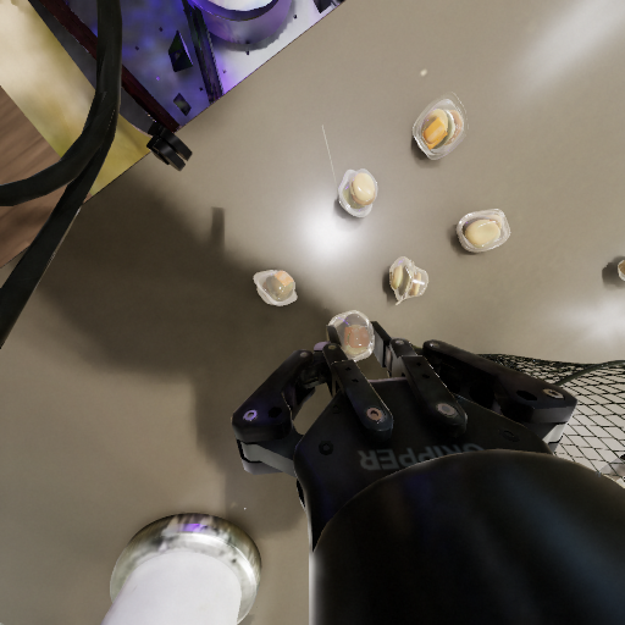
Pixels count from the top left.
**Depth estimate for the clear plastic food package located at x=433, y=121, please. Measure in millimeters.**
Roughly 168 mm.

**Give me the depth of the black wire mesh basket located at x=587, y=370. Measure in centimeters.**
About 12.8 cm from the camera.

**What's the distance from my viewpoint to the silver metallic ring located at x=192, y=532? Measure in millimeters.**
229 mm.

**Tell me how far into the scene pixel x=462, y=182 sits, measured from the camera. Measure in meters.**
The depth is 0.205 m.

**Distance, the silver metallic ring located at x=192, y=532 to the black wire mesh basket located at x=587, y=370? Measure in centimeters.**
Around 40.7 cm, point to point.

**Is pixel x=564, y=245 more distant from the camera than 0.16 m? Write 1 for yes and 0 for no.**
1

